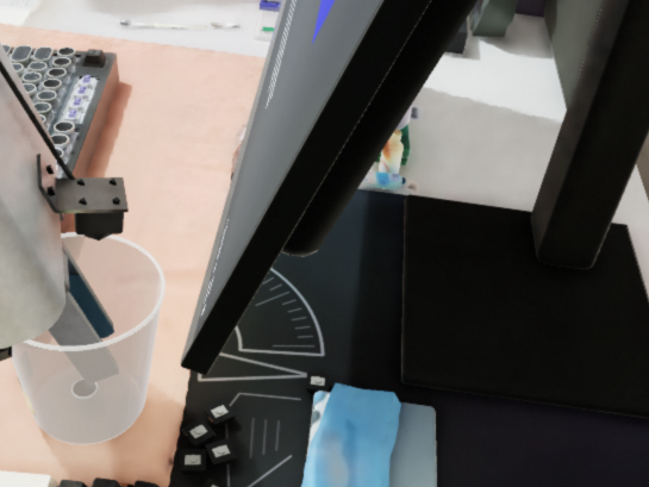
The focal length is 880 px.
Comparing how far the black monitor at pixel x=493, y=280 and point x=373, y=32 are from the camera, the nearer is point x=373, y=32.
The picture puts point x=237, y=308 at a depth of 38.3 cm.
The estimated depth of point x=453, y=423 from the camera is 56.2 cm.
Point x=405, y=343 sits 59.9 cm from the camera.
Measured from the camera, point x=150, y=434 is 52.6 cm away.
